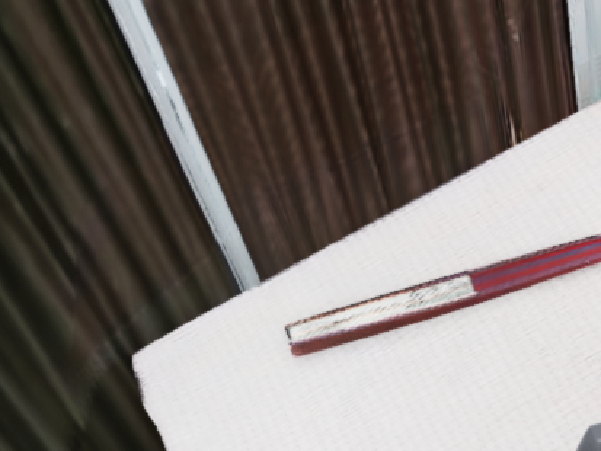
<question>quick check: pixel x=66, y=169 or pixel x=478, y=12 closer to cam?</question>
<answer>The nearer one is pixel x=66, y=169.</answer>
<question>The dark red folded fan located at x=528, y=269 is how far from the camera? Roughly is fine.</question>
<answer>It's roughly 1.3 meters from the lens.</answer>
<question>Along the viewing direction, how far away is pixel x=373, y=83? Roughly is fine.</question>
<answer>Roughly 1.5 meters.</answer>
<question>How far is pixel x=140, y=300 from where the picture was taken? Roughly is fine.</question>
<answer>Depth: 1.4 meters.</answer>
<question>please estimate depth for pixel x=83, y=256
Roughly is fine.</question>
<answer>It's about 1.3 meters away.</answer>
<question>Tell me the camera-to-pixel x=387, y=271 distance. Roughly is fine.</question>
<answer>Around 1.3 meters.</answer>
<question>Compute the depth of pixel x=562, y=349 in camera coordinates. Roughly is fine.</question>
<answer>Pixel x=562, y=349 sits about 1.2 meters away.</answer>
